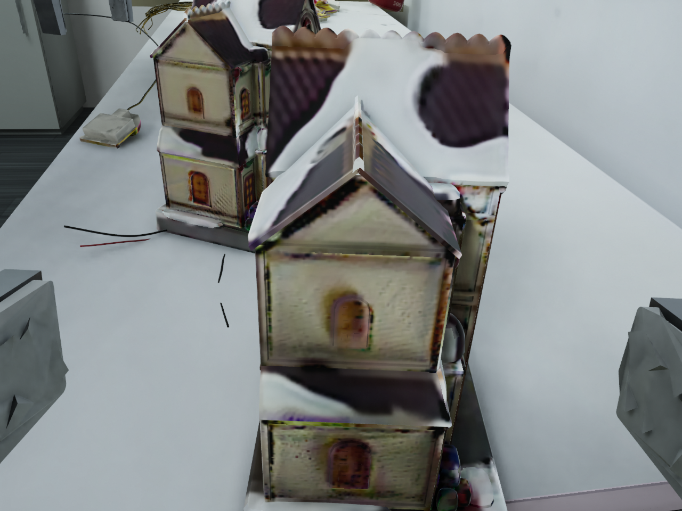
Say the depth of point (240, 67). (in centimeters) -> 27.0 cm
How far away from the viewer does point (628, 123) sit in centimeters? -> 51.5 cm
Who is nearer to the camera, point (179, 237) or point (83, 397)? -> point (83, 397)
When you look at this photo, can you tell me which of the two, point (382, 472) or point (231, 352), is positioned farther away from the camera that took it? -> point (231, 352)
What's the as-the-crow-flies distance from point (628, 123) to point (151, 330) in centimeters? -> 46.3 cm
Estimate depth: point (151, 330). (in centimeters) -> 24.4 cm
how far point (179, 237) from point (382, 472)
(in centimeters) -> 20.1 cm
